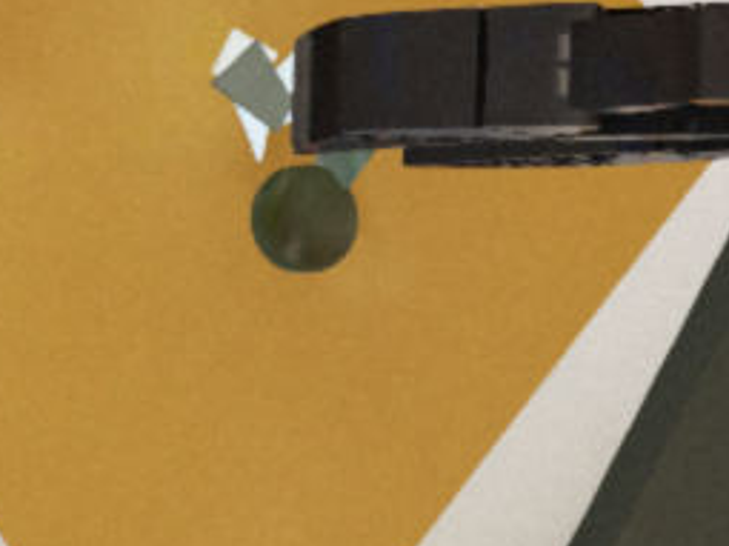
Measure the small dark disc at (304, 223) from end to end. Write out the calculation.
Real size ≈ 2.6 cm
Endpoints: (304, 165), (304, 273)
Size in pixels = 273 - 165 = 108 px
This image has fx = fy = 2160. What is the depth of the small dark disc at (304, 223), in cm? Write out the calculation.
Depth = focal length · real size / size in pixels = 2160 · 2.6 / 108 = 52.0 cm
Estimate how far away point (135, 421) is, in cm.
50.1
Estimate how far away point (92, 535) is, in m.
0.495
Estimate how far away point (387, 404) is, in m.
0.540
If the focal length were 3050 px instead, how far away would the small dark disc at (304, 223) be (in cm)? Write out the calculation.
Depth = focal length · real size / size in pixels = 3050 · 2.6 / 108 = 73.4 cm
